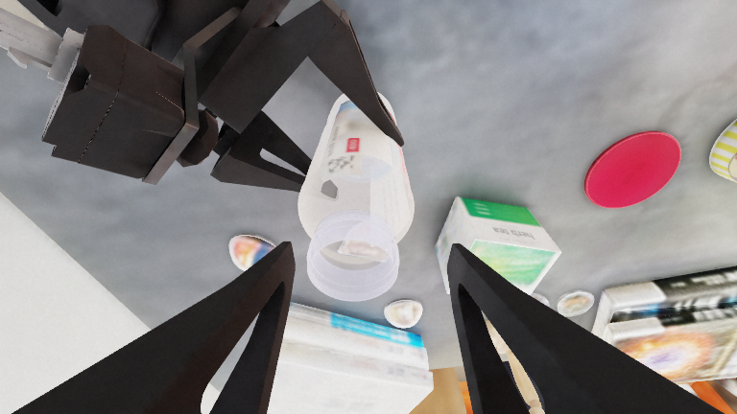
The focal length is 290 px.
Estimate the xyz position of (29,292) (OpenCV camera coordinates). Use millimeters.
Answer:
(-391, 99, 335)

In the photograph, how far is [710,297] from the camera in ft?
1.216

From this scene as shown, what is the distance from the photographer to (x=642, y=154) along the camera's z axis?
286 millimetres

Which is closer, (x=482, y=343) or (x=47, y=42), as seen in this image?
(x=47, y=42)

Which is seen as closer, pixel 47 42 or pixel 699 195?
pixel 47 42

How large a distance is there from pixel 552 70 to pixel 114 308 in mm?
615

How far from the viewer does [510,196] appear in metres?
0.319

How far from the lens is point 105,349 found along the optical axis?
0.400 metres

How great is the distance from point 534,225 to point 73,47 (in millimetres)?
332

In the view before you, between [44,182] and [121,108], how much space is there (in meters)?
0.385

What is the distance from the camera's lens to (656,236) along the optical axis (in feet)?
1.143

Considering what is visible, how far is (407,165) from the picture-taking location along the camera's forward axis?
11.75 inches

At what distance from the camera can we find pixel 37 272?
0.346 meters

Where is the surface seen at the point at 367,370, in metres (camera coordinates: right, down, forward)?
(-0.002, 0.221, 0.393)

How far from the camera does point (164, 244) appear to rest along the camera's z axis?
36.1 centimetres

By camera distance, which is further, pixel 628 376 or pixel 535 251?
pixel 535 251

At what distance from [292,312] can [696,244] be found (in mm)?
518
